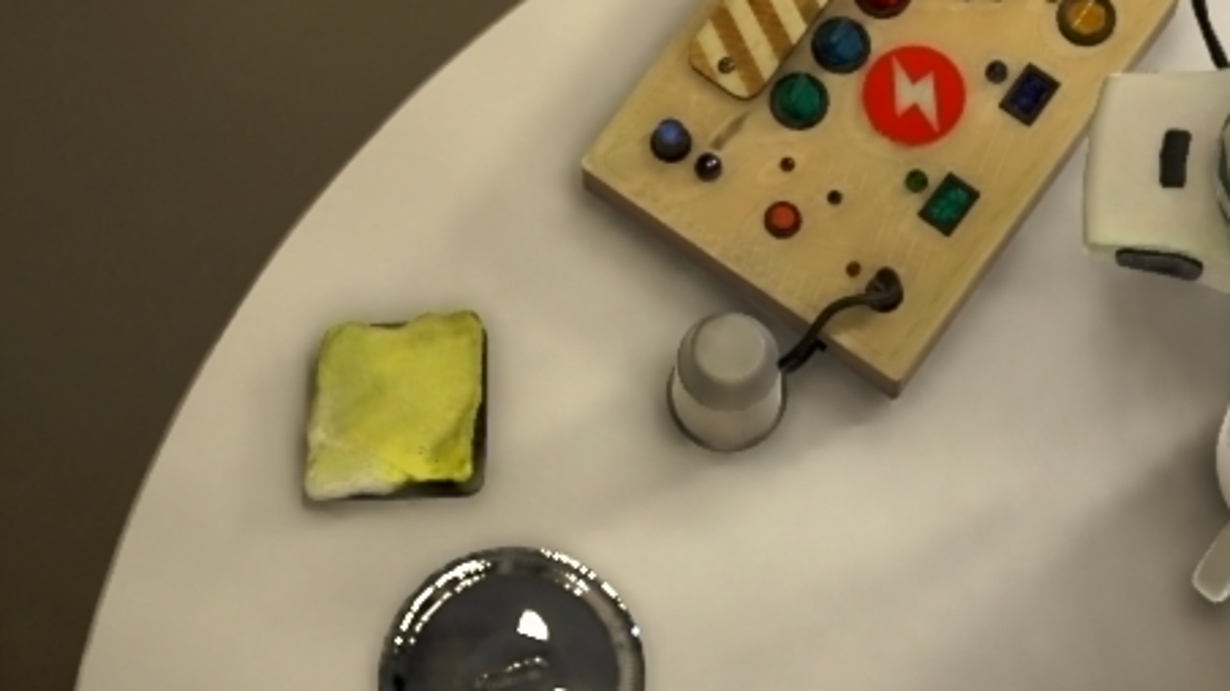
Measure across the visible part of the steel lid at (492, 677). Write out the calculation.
True size ≈ 10.0 cm
Endpoints: (378, 677), (644, 677)
Apparent size = 644 - 378 = 266 px
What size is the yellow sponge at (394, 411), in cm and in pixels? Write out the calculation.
True size ≈ 6.7 cm
Endpoints: (394, 324), (394, 500)
Apparent size = 500 - 324 = 176 px
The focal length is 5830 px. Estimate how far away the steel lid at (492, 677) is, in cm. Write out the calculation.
Depth = focal length * true size / apparent size = 5830 * 10.0 / 266 = 219.2 cm
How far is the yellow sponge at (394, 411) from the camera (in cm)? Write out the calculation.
Depth = focal length * true size / apparent size = 5830 * 6.7 / 176 = 221.9 cm
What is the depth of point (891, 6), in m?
2.246
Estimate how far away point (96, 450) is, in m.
2.954
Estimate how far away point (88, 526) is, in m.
2.942
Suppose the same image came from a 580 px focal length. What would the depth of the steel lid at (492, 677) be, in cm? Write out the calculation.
Depth = focal length * true size / apparent size = 580 * 10.0 / 266 = 21.8 cm
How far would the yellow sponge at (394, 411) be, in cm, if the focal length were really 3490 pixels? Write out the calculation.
Depth = focal length * true size / apparent size = 3490 * 6.7 / 176 = 132.9 cm
